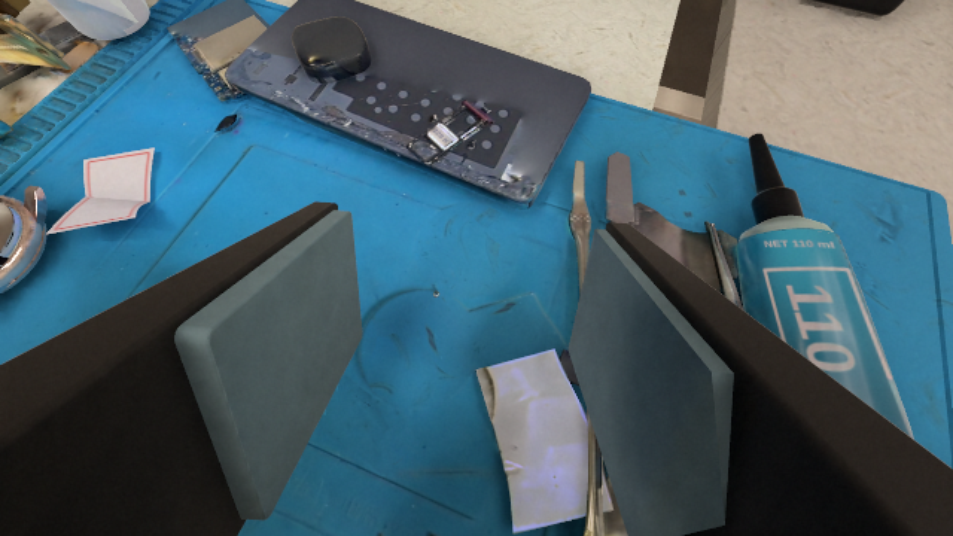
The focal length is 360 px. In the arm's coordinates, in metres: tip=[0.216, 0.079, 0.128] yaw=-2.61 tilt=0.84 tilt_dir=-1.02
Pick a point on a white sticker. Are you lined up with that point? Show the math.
White sticker: pixel (116, 188)
Going straight down, the gripper lands at: (469, 343)
Error right in the picture ≈ -0.151 m
Error up in the picture ≈ 0.054 m
Picture right, in the arm's axes = (cos(yaw), sin(yaw)) = (cos(-2.61), sin(-2.61)) = (-0.862, -0.507)
Picture up, in the arm's axes = (-sin(yaw), cos(yaw)) = (0.507, -0.862)
Move = error right · picture right + error up · picture up = -0.151 · (-0.862, -0.507) + 0.054 · (0.507, -0.862) = (0.158, 0.030) m
Target = tip + move = (0.216, 0.079) + (0.158, 0.030) = (0.374, 0.109) m
Distance to move = √(0.158² + 0.030²) = 0.161 m
Lined up (within 0.02 m)? 0.161 ≥ 0.02, so no
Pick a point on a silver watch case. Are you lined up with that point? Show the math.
Silver watch case: pixel (33, 230)
Going straight down, the gripper lands at: (469, 343)
Error right in the picture ≈ -0.166 m
Error up in the picture ≈ 0.030 m
Picture right, in the arm's axes = (cos(yaw), sin(yaw)) = (cos(-2.61), sin(-2.61)) = (-0.862, -0.507)
Picture up, in the arm's axes = (-sin(yaw), cos(yaw)) = (0.507, -0.862)
Move = error right · picture right + error up · picture up = -0.166 · (-0.862, -0.507) + 0.030 · (0.507, -0.862) = (0.158, 0.058) m
Target = tip + move = (0.216, 0.079) + (0.158, 0.058) = (0.374, 0.137) m
Distance to move = √(0.158² + 0.058²) = 0.168 m
Lined up (within 0.02 m)? 0.168 ≥ 0.02, so no
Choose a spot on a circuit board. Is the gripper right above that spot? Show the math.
Circuit board: pixel (198, 34)
Going straight down, the gripper lands at: (469, 343)
Error right in the picture ≈ -0.150 m
Error up in the picture ≈ 0.149 m
Picture right, in the arm's axes = (cos(yaw), sin(yaw)) = (cos(-2.61), sin(-2.61)) = (-0.862, -0.507)
Picture up, in the arm's axes = (-sin(yaw), cos(yaw)) = (0.507, -0.862)
Move = error right · picture right + error up · picture up = -0.150 · (-0.862, -0.507) + 0.149 · (0.507, -0.862) = (0.205, -0.052) m
Target = tip + move = (0.216, 0.079) + (0.205, -0.052) = (0.421, 0.027) m
Distance to move = √(0.205² + (-0.052)²) = 0.211 m
Lined up (within 0.02 m)? 0.211 ≥ 0.02, so no
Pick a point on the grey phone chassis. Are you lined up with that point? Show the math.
Grey phone chassis: pixel (523, 125)
Going straight down, the gripper lands at: (469, 343)
Error right in the picture ≈ 0.017 m
Error up in the picture ≈ 0.097 m
Picture right, in the arm's axes = (cos(yaw), sin(yaw)) = (cos(-2.61), sin(-2.61)) = (-0.862, -0.507)
Picture up, in the arm's axes = (-sin(yaw), cos(yaw)) = (0.507, -0.862)
Move = error right · picture right + error up · picture up = 0.017 · (-0.862, -0.507) + 0.097 · (0.507, -0.862) = (0.035, -0.092) m
Target = tip + move = (0.216, 0.079) + (0.035, -0.092) = (0.251, -0.013) m
Distance to move = √(0.035² + (-0.092)²) = 0.098 m
Lined up (within 0.02 m)? 0.098 ≥ 0.02, so no
